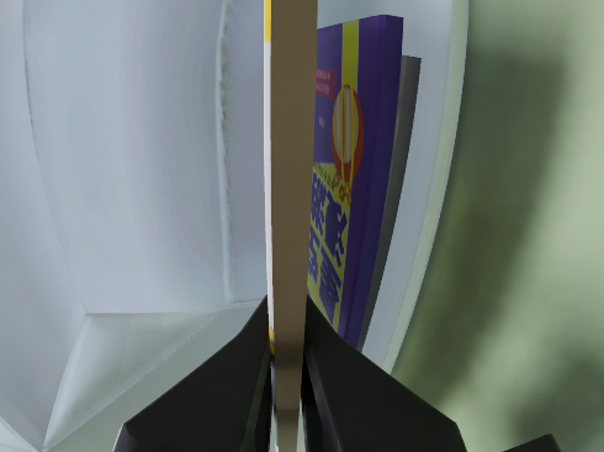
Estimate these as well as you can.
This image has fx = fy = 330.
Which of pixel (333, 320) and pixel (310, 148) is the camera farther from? Pixel (333, 320).
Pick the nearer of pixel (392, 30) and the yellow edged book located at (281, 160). The yellow edged book located at (281, 160).
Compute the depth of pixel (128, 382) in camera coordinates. About 26.4 cm.
